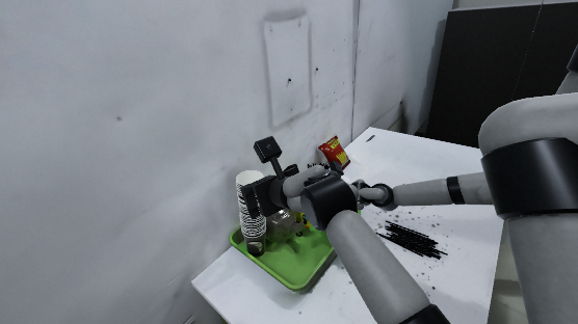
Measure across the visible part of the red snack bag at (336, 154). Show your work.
Physical size ≈ 13.6 cm
Edges: (327, 141), (345, 168)
Size in the image = √((345 − 327)² + (168 − 141)²) = 32 px
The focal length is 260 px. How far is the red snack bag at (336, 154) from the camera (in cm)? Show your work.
Distance from the camera = focal length × physical size ÷ size in the image = 260 × 13.6 ÷ 32 = 110.5 cm
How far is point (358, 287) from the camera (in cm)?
29.8
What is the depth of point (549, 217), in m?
0.211
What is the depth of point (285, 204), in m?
0.462
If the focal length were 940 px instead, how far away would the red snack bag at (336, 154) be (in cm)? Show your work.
Distance from the camera = focal length × physical size ÷ size in the image = 940 × 13.6 ÷ 32 = 399.5 cm
